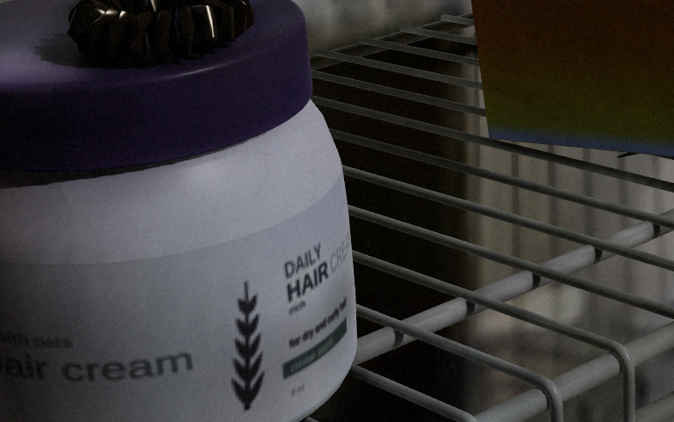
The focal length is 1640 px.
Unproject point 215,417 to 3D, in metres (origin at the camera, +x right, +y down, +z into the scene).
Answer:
(-0.025, 0.043, 0.343)

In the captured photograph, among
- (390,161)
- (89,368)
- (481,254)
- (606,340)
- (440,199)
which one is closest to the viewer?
(89,368)

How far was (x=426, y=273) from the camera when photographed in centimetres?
82.1

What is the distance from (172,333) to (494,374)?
554mm

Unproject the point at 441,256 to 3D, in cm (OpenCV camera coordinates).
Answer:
(5.3, 2.3, 82.6)

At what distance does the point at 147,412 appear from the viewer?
1.110 feet

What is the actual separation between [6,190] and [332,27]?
1.395 ft

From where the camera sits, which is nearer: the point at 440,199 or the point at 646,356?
the point at 646,356

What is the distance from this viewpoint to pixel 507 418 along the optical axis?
370 mm

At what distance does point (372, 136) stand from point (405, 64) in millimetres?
38

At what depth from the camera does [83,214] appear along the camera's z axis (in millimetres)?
328

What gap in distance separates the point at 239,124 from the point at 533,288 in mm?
138

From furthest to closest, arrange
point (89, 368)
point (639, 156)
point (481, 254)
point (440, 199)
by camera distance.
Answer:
1. point (639, 156)
2. point (440, 199)
3. point (481, 254)
4. point (89, 368)

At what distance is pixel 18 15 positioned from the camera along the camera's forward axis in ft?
1.242

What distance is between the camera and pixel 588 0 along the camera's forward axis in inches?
19.65

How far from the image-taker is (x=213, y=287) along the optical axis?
335 millimetres

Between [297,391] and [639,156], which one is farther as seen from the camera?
[639,156]

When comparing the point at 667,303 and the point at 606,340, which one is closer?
the point at 606,340

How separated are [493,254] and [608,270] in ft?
1.561

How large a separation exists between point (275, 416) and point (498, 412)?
0.053 m

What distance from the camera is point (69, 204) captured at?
32.8 centimetres

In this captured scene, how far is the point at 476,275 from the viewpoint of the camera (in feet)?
2.775

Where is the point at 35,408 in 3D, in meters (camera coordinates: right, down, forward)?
(-0.063, 0.041, 0.341)
